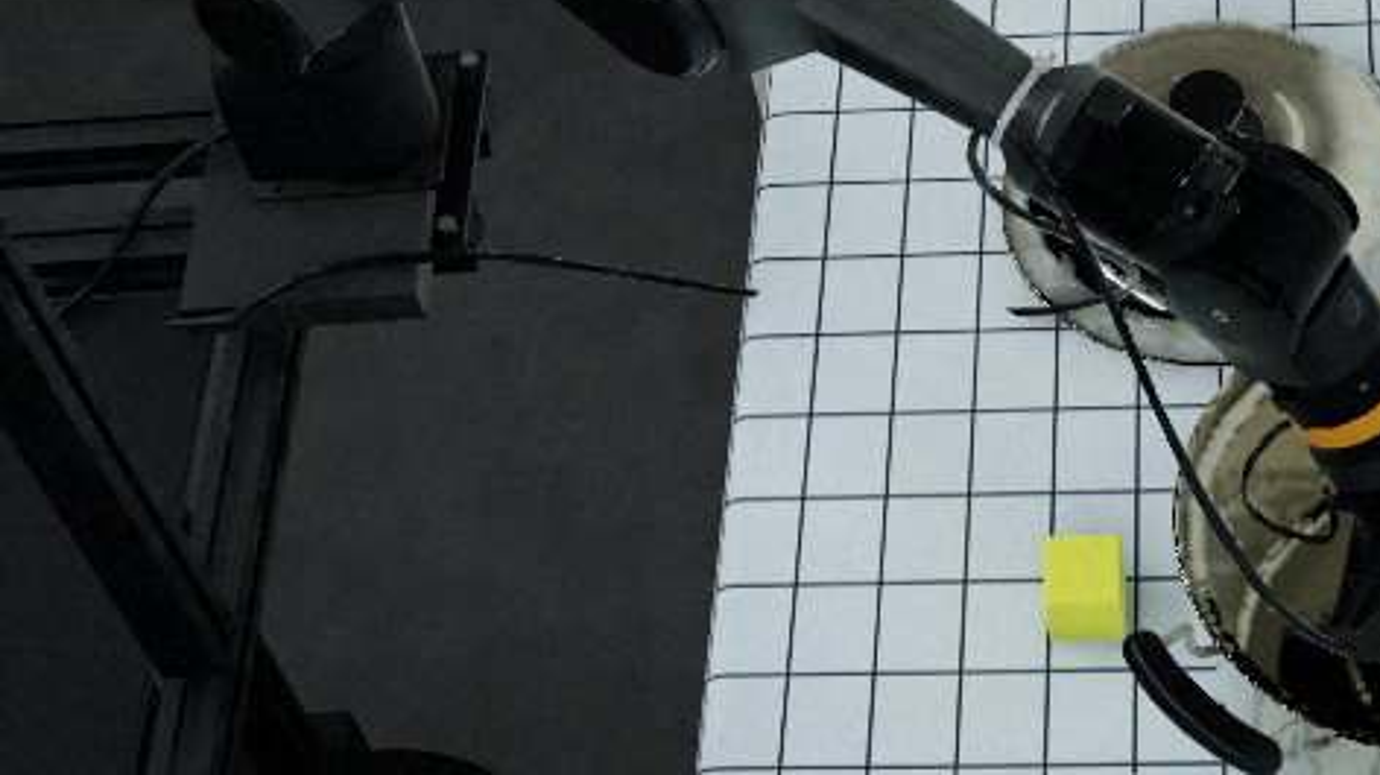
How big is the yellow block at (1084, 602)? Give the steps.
Actual size ≈ 4.7 cm
Edge pixels: (1084, 535), (1084, 639)
Size in the image = 639 − 535 = 104 px
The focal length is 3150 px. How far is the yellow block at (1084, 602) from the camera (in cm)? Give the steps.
Depth = focal length × actual size / size in the image = 3150 × 4.7 / 104 = 142.4 cm
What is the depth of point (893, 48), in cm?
120.4
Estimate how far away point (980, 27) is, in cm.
121.2
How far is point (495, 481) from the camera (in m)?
2.405
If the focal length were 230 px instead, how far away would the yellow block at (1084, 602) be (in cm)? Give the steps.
Depth = focal length × actual size / size in the image = 230 × 4.7 / 104 = 10.4 cm
